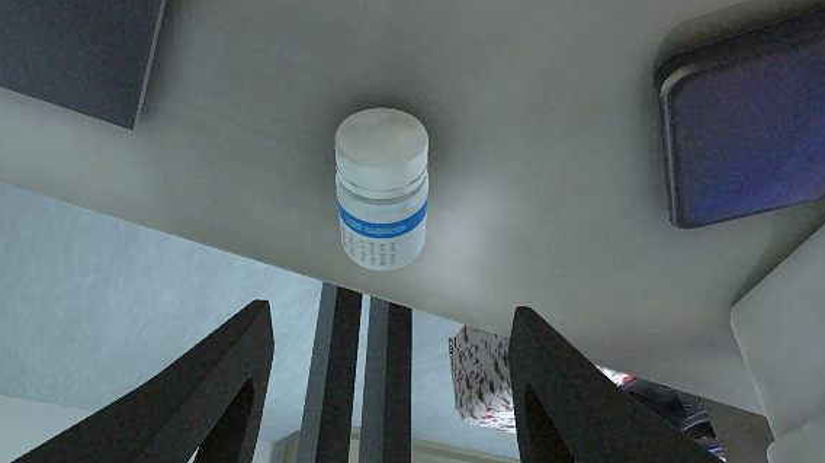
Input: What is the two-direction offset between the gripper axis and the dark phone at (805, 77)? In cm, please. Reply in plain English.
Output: The in-plane displacement from the gripper axis to the dark phone at (805, 77) amounts to 11.1 cm to the right and 3.6 cm up.
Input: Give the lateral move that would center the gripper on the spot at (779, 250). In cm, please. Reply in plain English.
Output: The side offset from the fingertips to the spot at (779, 250) works out to 15.5 cm to the right.
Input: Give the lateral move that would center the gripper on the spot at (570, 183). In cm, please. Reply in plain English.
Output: The side offset from the fingertips to the spot at (570, 183) works out to 6.0 cm to the right.
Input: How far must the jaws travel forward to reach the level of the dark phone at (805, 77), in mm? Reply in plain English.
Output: Along the gripper's pointing direction, the dark phone at (805, 77) lies ahead of the fingertips by 55 mm.
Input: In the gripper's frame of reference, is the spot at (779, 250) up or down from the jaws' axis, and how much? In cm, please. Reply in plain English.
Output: The up/down offset of the spot at (779, 250) from the tool axis, in the gripper's frame, is 4.7 cm down.
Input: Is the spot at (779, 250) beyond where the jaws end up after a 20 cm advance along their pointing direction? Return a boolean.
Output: False
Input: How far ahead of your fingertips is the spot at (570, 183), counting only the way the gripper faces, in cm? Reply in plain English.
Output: Moving straight along its axis, the tool tip reaches the level of the spot at (570, 183) after 7.9 cm.
